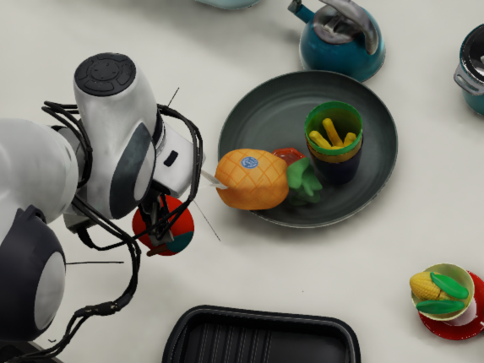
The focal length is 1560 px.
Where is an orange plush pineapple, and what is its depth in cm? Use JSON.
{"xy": [266, 182], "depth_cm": 206.3}
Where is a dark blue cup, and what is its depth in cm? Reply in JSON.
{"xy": [349, 166], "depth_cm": 208.9}
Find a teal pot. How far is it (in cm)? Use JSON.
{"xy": [472, 99], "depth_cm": 215.5}
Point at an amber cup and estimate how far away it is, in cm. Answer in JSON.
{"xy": [348, 154], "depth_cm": 206.2}
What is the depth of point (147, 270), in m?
2.136
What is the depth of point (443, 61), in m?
2.230
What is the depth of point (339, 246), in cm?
211.2
